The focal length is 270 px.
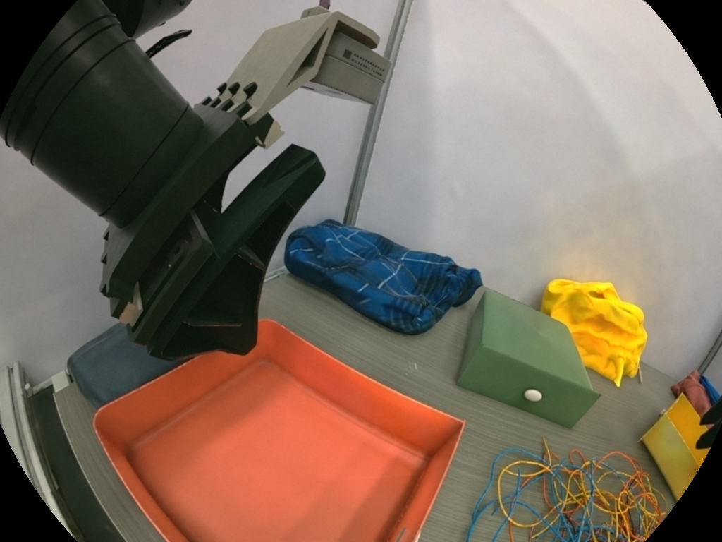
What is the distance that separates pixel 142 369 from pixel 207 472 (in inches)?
4.05

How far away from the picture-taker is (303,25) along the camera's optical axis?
0.071 meters

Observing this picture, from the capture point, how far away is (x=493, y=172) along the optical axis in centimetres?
51.9

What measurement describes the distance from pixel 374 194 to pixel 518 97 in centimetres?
42.9

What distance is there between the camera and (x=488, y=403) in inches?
10.88

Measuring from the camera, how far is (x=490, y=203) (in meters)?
0.543

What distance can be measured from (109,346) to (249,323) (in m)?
0.195

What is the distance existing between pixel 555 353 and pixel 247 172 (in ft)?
1.660

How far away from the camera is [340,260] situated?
43.0 centimetres

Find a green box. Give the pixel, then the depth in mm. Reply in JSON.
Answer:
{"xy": [535, 350], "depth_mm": 280}

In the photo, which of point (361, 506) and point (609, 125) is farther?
point (609, 125)

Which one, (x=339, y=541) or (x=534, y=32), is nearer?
(x=339, y=541)

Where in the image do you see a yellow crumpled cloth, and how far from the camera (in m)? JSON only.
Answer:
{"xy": [610, 353], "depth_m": 0.372}

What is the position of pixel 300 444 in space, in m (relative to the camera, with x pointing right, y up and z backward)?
(-0.051, -0.145, -0.190)

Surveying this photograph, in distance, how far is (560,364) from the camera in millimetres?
260

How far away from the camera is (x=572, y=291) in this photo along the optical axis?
0.419 metres

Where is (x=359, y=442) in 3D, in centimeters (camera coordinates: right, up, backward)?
(-0.1, -15.1, -20.5)

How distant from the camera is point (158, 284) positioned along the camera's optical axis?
0.246ft

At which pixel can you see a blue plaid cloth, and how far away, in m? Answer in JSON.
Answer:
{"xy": [372, 266], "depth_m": 0.426}

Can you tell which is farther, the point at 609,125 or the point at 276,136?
the point at 609,125
